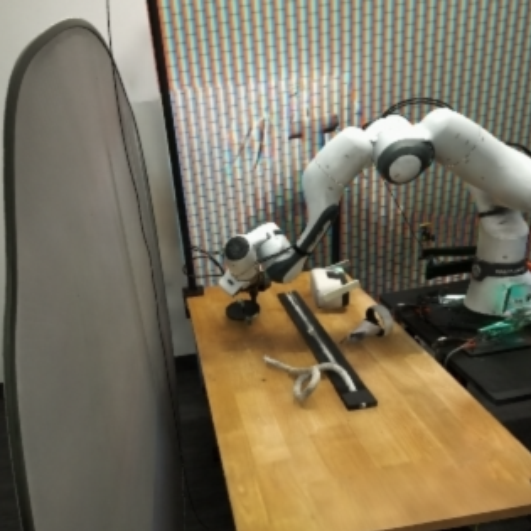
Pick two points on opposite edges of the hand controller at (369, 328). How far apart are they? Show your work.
Actual size: about 11.5 cm
Edge pixels: (357, 341), (387, 311)
Size in the image = sqrt((387 - 357)^2 + (341 - 311)^2) = 42 px
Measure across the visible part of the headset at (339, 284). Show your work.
Actual size: about 14.4 cm
Edge pixels: (311, 292), (358, 279)
Size in the image = sqrt((358 - 311)^2 + (292 - 279)^2) = 49 px
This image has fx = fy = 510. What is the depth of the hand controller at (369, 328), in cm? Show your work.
Depth = focal length * actual size / size in the image = 510 * 11.5 / 42 = 139.6 cm
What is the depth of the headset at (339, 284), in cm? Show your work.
Depth = focal length * actual size / size in the image = 510 * 14.4 / 49 = 149.9 cm
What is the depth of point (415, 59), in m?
1.923
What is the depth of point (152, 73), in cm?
212.5
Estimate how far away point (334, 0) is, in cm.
180.9
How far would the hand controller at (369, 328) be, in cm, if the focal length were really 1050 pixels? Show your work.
Depth = focal length * actual size / size in the image = 1050 * 11.5 / 42 = 287.5 cm
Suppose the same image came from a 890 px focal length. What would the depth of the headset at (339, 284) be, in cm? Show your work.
Depth = focal length * actual size / size in the image = 890 * 14.4 / 49 = 261.6 cm
